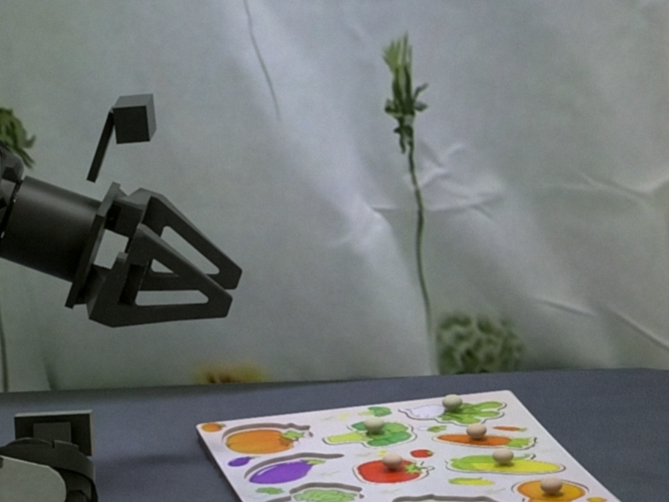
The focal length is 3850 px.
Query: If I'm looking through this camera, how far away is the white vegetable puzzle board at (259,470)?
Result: 8 ft
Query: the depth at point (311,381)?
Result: 9 ft
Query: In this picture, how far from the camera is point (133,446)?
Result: 9 ft
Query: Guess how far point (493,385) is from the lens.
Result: 9 ft
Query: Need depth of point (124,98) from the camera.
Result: 8 ft
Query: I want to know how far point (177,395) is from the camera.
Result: 9 ft
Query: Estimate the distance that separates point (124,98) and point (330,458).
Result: 1 ft
